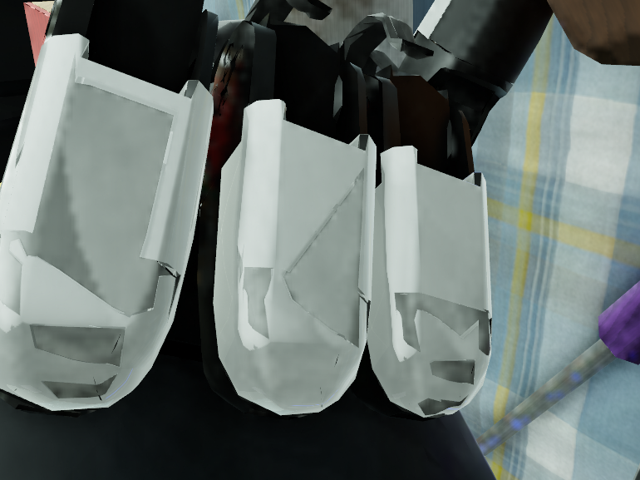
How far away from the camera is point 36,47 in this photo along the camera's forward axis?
378 millimetres

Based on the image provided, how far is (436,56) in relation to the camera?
4.79 inches

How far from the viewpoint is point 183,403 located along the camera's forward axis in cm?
9.1

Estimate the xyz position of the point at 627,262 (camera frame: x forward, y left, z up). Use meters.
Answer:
(0.187, -0.090, -0.007)

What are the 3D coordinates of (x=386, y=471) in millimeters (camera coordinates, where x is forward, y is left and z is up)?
(97, -10, -35)

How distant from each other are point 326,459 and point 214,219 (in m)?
0.042

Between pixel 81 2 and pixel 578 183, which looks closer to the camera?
pixel 81 2

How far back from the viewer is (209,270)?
0.071 metres

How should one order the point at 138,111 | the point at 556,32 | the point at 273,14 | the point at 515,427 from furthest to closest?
the point at 515,427, the point at 556,32, the point at 273,14, the point at 138,111

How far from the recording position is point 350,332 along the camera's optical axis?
6.4 cm

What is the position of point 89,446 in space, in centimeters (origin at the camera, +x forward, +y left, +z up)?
(7.9, 2.8, -2.5)

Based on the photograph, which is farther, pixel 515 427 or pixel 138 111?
pixel 515 427

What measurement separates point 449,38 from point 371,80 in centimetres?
3.5

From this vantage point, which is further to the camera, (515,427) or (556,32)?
(515,427)

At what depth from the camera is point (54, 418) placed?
81 millimetres

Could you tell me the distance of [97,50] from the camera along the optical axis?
70 millimetres

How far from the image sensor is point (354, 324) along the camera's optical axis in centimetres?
6.5

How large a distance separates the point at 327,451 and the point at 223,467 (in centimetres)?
1.7

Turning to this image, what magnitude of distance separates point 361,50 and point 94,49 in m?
0.056

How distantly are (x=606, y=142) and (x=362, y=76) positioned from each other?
0.408 feet

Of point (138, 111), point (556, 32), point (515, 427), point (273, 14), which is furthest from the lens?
point (515, 427)

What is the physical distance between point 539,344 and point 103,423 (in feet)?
0.574

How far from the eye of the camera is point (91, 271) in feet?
0.175
